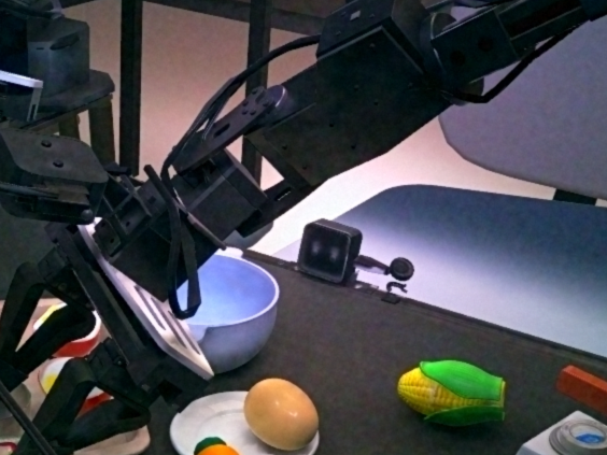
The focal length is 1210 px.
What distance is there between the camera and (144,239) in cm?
62.1

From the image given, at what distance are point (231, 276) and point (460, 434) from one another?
0.743ft

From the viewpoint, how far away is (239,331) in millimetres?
864

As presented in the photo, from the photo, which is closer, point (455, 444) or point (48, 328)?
point (48, 328)

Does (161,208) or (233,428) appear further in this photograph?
(233,428)

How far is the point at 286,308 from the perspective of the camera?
1.00m

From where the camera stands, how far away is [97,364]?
611 millimetres

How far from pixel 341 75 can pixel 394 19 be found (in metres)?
0.04

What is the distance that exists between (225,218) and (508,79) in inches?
6.61

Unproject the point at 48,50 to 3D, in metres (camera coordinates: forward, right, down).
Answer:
(1.324, -0.278, -0.194)

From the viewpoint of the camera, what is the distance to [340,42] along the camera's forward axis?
1.892 ft

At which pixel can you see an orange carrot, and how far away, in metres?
(206,452), 0.746 metres

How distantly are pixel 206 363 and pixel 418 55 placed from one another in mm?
189

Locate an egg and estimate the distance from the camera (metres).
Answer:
[282, 400], 0.792 metres

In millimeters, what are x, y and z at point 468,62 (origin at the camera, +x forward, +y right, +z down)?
(565, 77, -77)

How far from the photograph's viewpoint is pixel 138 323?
0.65m

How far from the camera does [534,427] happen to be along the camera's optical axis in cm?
86.5

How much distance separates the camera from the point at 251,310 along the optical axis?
3.128 feet
